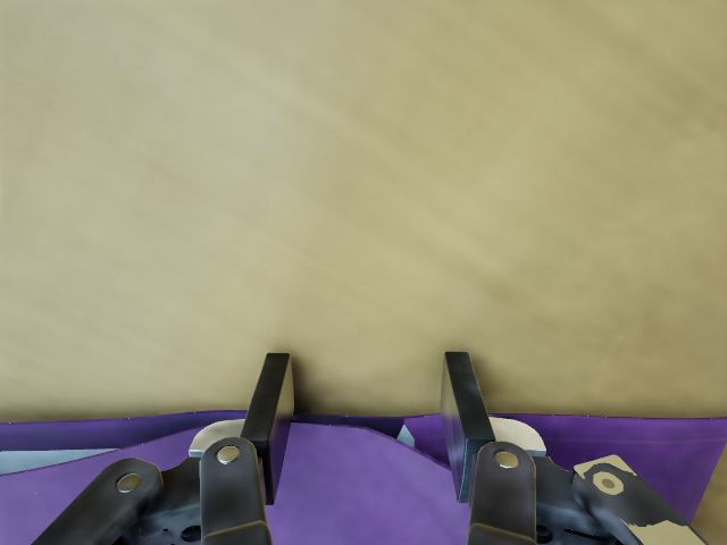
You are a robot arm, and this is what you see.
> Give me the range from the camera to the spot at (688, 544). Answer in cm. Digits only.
8.6
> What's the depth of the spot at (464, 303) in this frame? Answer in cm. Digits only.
14.0
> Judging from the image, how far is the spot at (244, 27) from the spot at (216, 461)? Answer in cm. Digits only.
9.6
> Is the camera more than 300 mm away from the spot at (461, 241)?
no
